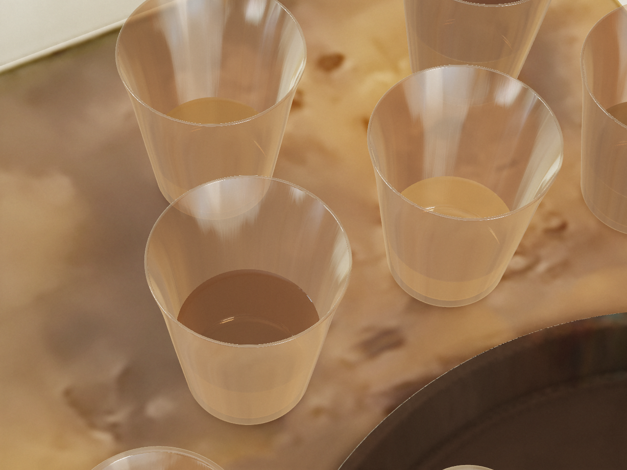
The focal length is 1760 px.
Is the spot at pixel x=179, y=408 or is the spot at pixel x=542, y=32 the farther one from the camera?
the spot at pixel x=542, y=32
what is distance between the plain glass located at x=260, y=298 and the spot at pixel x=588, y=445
144 mm
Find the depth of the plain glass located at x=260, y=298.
709 mm
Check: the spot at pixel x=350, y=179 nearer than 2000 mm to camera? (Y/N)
Y
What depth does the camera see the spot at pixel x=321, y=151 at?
794 mm
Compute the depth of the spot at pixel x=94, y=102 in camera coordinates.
805 mm
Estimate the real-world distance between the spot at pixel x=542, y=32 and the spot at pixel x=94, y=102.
214 mm
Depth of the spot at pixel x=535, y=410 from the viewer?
719 mm
